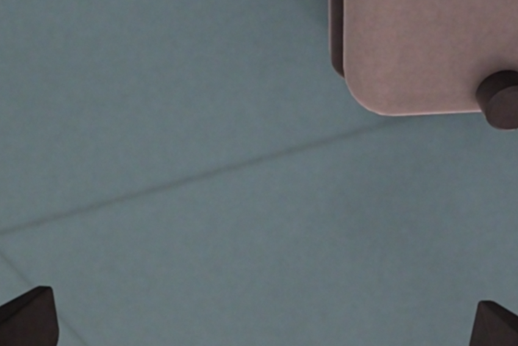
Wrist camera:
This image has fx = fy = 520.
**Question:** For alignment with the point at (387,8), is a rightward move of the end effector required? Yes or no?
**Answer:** yes

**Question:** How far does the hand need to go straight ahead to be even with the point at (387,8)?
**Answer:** Roughly 0.299 m.

